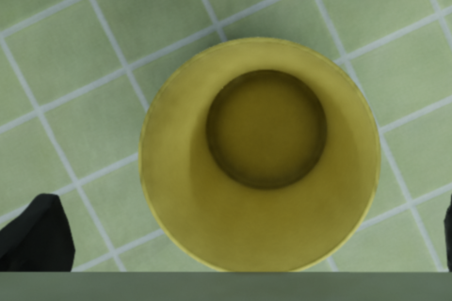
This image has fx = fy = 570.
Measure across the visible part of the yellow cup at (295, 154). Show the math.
True size ≈ 7.6 cm
Endpoints: (138, 154), (381, 154)
Size in pixels = 381 − 138 = 243 px
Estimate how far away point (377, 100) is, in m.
0.28
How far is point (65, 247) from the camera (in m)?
0.15
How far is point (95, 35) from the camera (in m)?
0.27
